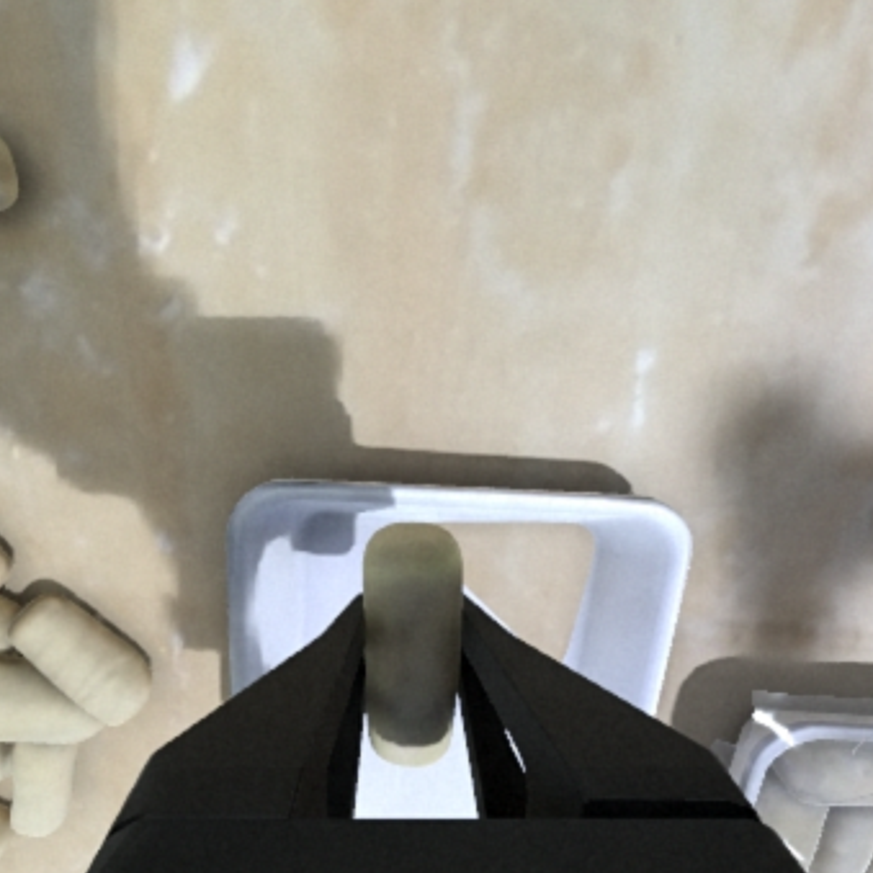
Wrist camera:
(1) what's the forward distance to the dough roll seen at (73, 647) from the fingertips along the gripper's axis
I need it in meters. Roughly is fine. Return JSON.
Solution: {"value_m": 0.05}
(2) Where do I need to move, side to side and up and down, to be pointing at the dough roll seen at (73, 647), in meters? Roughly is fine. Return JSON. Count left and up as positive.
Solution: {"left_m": 0.14, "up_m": -0.05}
